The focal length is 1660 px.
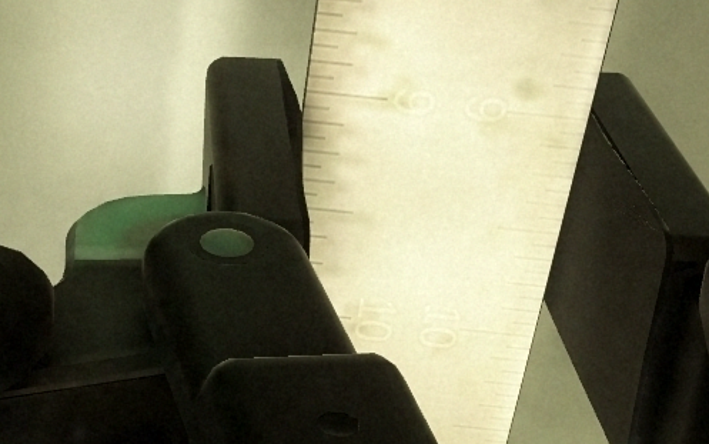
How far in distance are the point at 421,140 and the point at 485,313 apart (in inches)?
0.84

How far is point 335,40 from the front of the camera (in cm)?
14.8

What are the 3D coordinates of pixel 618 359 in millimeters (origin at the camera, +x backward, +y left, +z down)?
(-144, -22, 12)

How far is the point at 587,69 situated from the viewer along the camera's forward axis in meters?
0.150

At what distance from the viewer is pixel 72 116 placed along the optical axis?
270 millimetres

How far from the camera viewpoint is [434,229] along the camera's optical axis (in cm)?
16.0

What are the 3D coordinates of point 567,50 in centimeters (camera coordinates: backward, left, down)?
(-14.9, -1.9, -1.5)

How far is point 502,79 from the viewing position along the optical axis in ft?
0.494

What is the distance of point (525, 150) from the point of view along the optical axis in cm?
15.5

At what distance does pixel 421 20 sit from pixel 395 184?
0.057 feet

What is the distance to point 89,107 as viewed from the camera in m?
0.269

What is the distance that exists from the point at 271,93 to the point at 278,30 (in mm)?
114

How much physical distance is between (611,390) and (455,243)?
23mm

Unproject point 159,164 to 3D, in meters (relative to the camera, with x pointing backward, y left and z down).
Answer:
(-0.276, 0.033, -0.010)

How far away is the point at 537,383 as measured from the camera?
0.310 meters

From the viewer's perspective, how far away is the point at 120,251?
0.129 m

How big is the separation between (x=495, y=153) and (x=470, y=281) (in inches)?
0.59

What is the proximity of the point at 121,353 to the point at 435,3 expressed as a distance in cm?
4.8
